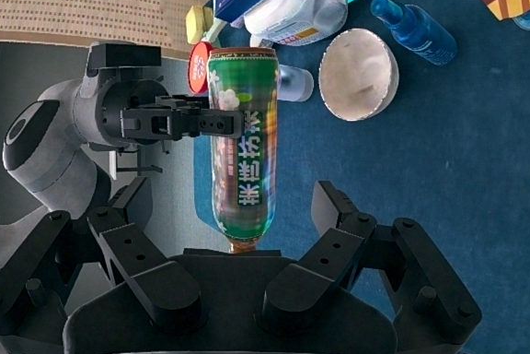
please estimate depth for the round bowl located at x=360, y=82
14.6 in
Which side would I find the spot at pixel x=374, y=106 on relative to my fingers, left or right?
right
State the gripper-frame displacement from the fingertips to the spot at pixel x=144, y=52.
left by 4.1 in / up by 3.2 in / forward by 7.6 in
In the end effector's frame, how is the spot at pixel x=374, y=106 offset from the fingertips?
right by 7.4 in / up by 0.7 in / forward by 8.3 in
